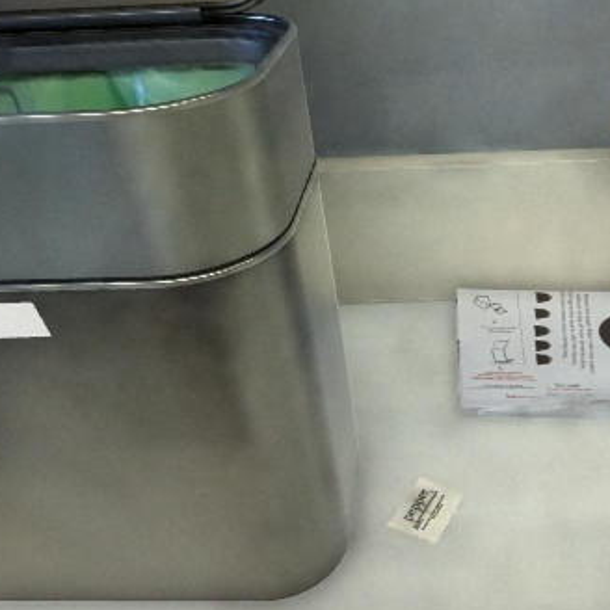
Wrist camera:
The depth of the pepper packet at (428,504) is 320 mm.
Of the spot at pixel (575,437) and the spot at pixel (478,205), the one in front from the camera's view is the spot at pixel (575,437).
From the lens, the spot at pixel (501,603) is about 268 mm away.
